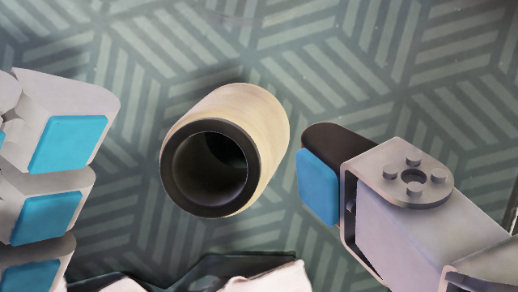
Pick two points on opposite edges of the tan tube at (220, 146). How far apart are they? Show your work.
Actual span ≈ 3.5 cm
Endpoints: (186, 112), (263, 189)
Apparent span = √((263 − 186)² + (189 − 112)²) = 109 px
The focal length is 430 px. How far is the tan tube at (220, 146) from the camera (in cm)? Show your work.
Distance = focal length × actual span ÷ apparent span = 430 × 3.5 ÷ 109 = 13.8 cm
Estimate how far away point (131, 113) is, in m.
0.239
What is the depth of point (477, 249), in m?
0.094
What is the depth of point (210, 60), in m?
0.233
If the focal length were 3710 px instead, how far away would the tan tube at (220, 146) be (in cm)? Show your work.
Distance = focal length × actual span ÷ apparent span = 3710 × 3.5 ÷ 109 = 119.1 cm
